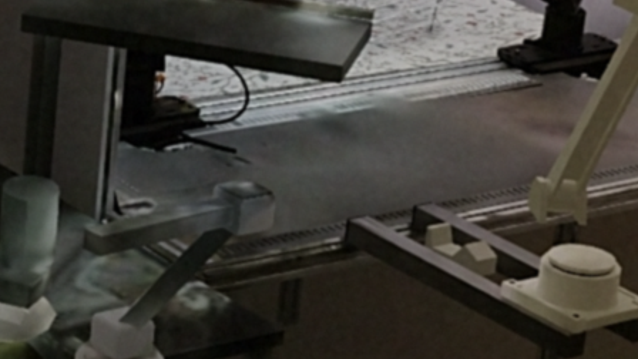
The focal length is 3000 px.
<question>How far back from the lens is pixel <402, 91>?
(A) 6.52 m
(B) 4.32 m</question>
<answer>B</answer>
<question>How far is pixel <516, 64> from me, looking through this camera?
(A) 4.51 m
(B) 8.95 m
(C) 17.79 m</question>
<answer>A</answer>
<question>Let me know the depth of pixel <83, 130>.
(A) 7.72 m
(B) 15.91 m
(C) 3.74 m</question>
<answer>C</answer>
